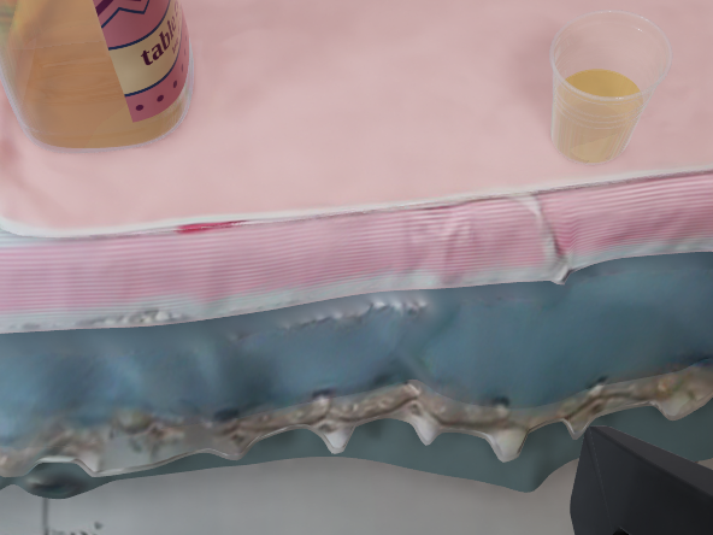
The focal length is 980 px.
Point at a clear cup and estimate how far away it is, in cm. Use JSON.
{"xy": [605, 117], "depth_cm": 56.3}
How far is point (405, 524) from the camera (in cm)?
98.0
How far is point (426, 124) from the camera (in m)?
0.638
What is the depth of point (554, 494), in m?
0.974
